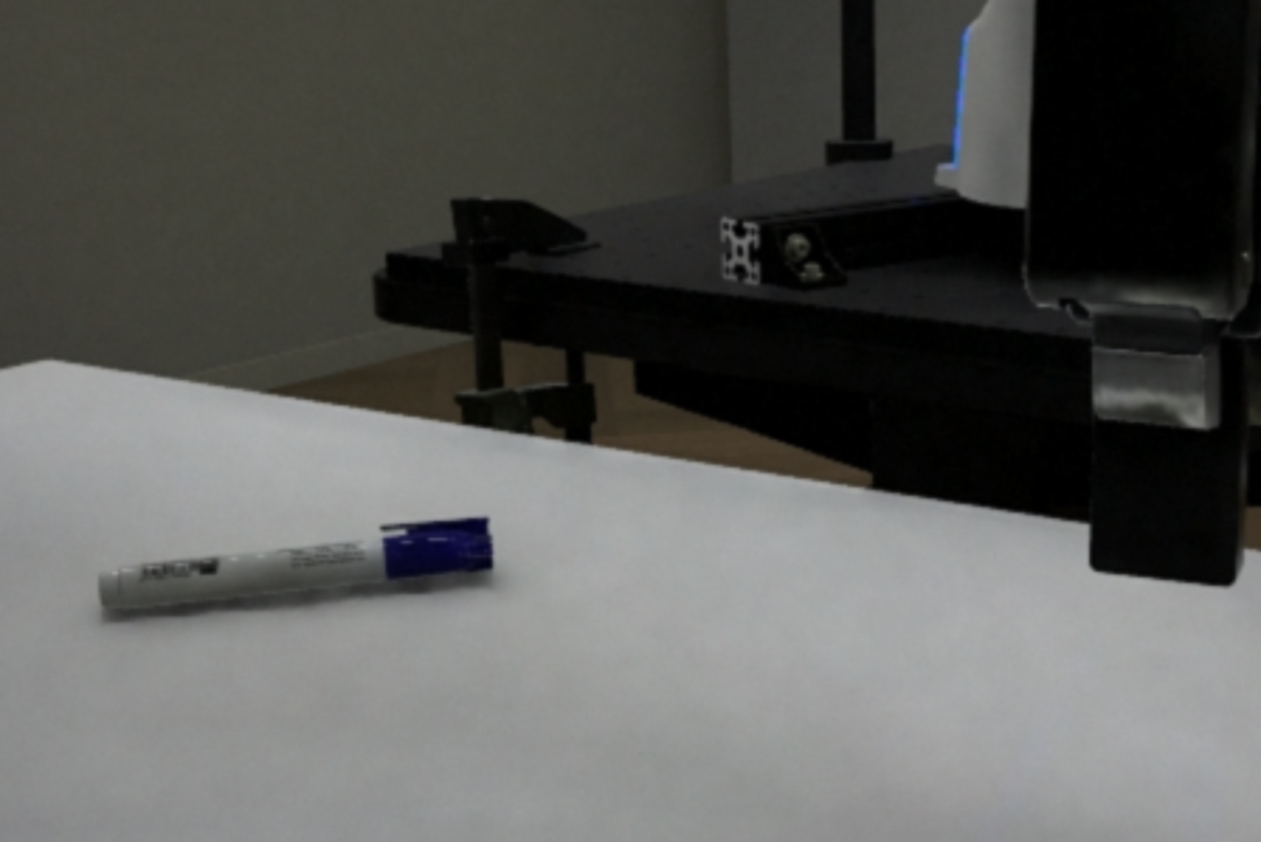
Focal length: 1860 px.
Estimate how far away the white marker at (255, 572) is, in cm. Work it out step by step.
Physical size ≈ 9.4 cm
Edge pixels: (98, 590), (385, 559)
Size in the image = √((385 - 98)² + (590 - 559)²) = 289 px
Depth = focal length · physical size / size in the image = 1860 · 9.4 / 289 = 60.5 cm
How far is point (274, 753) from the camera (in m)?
0.522
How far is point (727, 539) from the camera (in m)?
0.704
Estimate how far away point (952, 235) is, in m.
0.977
